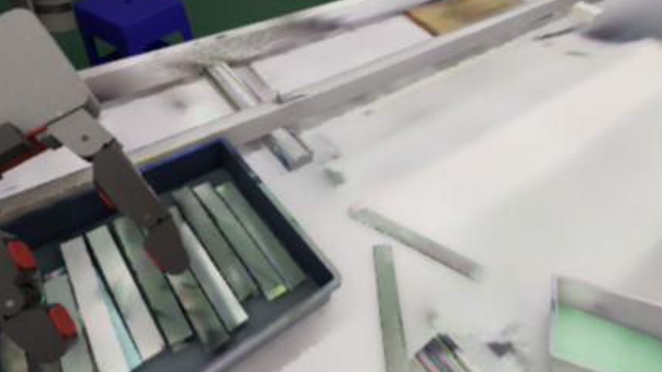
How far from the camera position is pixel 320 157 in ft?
2.076

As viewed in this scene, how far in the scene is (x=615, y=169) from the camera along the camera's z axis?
0.672 m

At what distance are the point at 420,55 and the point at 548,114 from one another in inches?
10.43

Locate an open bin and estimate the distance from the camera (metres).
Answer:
(637, 363), 0.455 metres

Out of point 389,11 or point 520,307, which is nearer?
point 520,307

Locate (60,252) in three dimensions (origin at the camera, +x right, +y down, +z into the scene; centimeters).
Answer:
(-33.2, 8.1, 48.1)

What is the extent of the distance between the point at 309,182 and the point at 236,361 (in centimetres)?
27.3

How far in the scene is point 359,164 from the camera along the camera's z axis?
0.629 meters

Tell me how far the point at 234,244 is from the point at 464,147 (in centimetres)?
41.2

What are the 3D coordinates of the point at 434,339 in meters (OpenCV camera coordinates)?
(0.111, 0.164, 0.430)

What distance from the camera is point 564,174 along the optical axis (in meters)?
0.654

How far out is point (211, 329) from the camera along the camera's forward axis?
426 mm

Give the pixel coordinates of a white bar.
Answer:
(91,305)

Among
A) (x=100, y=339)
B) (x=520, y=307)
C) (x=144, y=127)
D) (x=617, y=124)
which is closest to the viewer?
(x=100, y=339)

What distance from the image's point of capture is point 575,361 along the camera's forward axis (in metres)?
0.404

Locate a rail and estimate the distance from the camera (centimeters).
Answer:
[344, 91], 67.4 centimeters

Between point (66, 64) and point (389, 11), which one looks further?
point (389, 11)

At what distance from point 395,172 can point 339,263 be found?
18.8cm

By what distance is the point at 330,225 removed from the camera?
0.546m

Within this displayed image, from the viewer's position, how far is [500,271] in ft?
1.713
